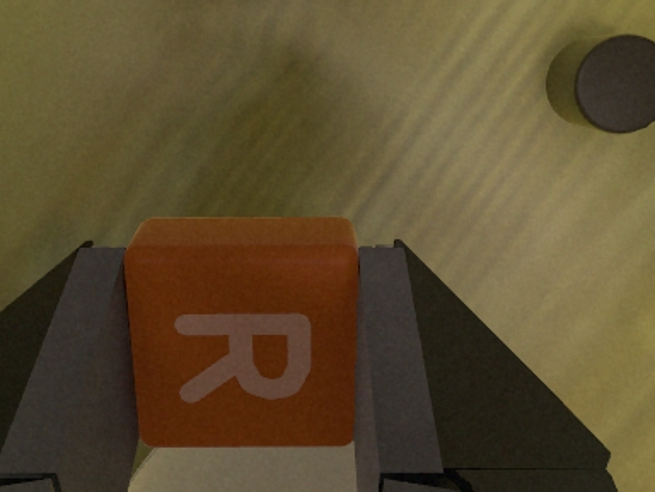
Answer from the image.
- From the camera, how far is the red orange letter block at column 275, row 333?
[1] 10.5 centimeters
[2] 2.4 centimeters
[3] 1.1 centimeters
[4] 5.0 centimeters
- 1
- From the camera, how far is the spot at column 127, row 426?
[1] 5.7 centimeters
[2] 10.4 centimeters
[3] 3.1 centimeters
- 2
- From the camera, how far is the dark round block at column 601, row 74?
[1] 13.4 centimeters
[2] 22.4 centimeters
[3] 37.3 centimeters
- 2
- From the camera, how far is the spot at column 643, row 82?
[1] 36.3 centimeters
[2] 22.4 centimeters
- 2
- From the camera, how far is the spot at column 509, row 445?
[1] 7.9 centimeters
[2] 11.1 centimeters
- 1
